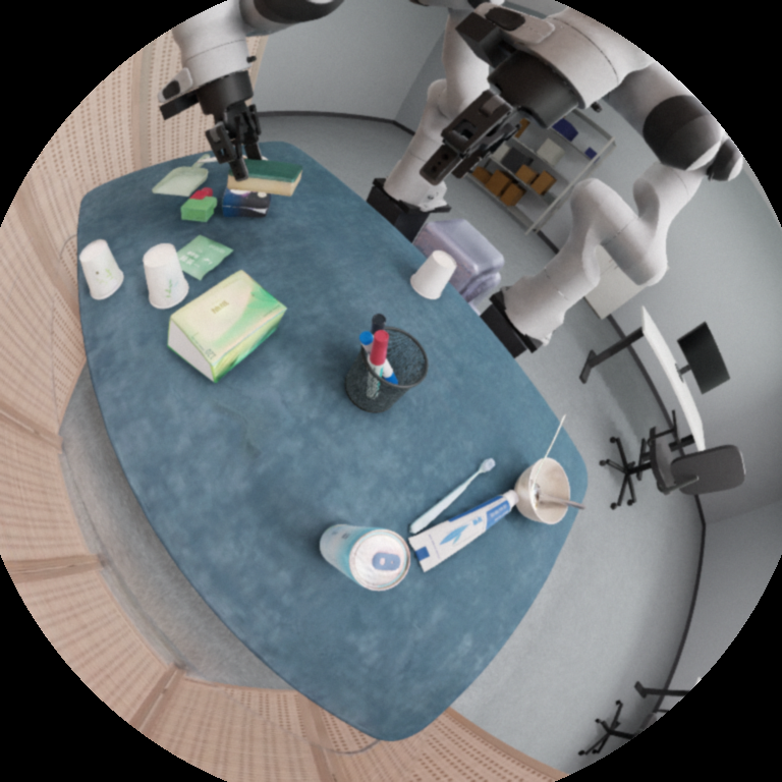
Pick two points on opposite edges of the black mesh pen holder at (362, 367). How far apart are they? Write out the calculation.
Physical size ≈ 12.7 cm
Edge pixels: (349, 398), (418, 341)
Size in pixels = √((418 - 349)² + (398 - 341)²) = 89 px
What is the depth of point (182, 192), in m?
0.45
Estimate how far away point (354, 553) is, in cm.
20.6
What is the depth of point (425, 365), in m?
0.37
